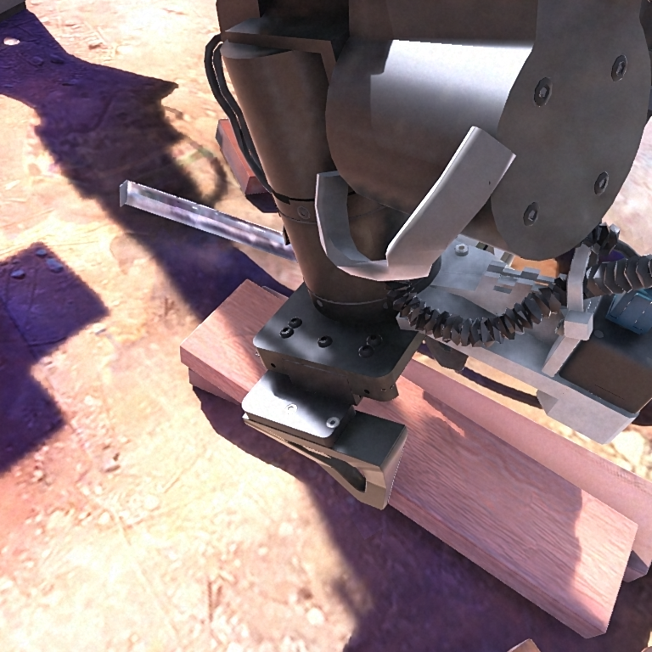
Operator: Estimate the real-world distance between the surface at (501, 560) and the surface at (417, 92). (Unit: centimetres) Just the number.
Robot: 23.7
Operator: how far between the surface at (375, 210) and the surface at (361, 92)
(Unit: centimetres) Just the number.
Robot: 5.8
Operator: Give an estimate of the distance between the surface at (637, 281) and the surface at (474, 103). (Unit: centimetres) Just the number.
Robot: 8.3
Operator: Give the range difference of the surface at (283, 33) relative to the surface at (474, 103). (Unit: centimetres) Just the number.
Robot: 5.0
Operator: Of the surface at (637, 281) and the surface at (417, 92), is the latter farther from the camera?
Robot: No
Operator: The surface at (375, 210) closer than 10cm to the lens?
Robot: No
Operator: The surface at (501, 560) or the surface at (361, 92): which one is nearer the camera?
Robot: surface at (361, 92)
